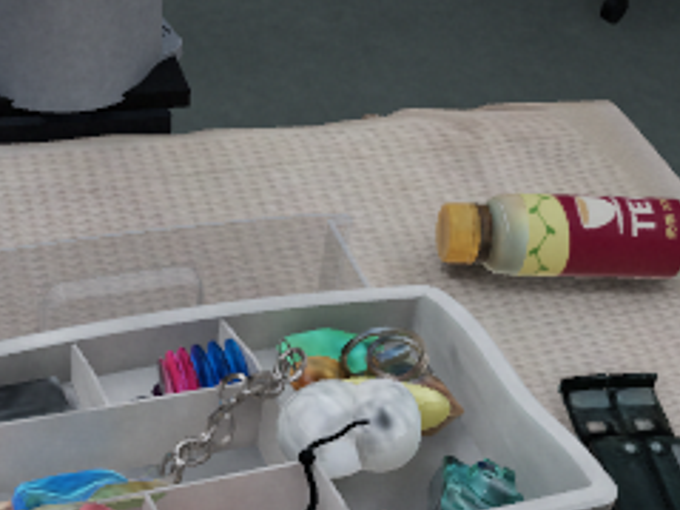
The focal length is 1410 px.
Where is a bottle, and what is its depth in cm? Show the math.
Position in the image: (573, 235)
Opposite edges: (590, 276), (592, 196)
Size in the image = √((592 - 590)² + (276 - 196)²) = 80 px
Actual size ≈ 5.1 cm
Depth = focal length × actual size / size in the image = 1410 × 5.1 / 80 = 89.9 cm
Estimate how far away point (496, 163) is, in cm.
102.3
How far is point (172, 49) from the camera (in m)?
1.023
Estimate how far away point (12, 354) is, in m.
0.516
